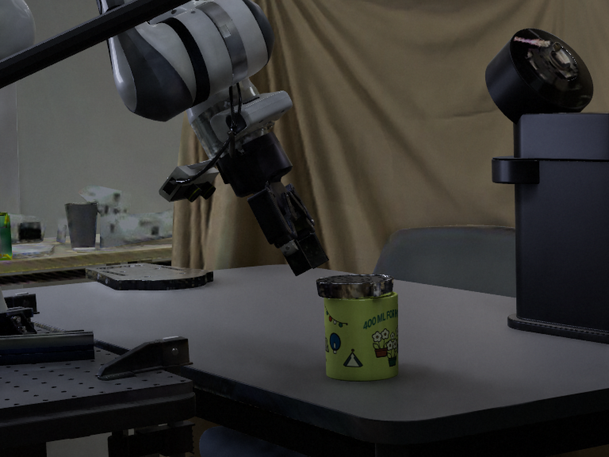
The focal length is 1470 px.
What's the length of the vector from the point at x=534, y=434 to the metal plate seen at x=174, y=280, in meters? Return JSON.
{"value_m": 1.08}

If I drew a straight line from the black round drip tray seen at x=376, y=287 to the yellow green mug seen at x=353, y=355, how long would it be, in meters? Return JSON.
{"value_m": 0.08}

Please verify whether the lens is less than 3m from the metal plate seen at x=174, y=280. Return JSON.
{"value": true}

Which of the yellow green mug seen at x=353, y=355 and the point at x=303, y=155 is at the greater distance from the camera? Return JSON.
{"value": "point at x=303, y=155"}

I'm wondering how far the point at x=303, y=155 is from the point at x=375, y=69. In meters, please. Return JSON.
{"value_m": 0.23}

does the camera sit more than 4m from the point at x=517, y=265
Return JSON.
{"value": false}

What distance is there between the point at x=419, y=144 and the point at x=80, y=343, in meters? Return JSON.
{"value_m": 1.27}

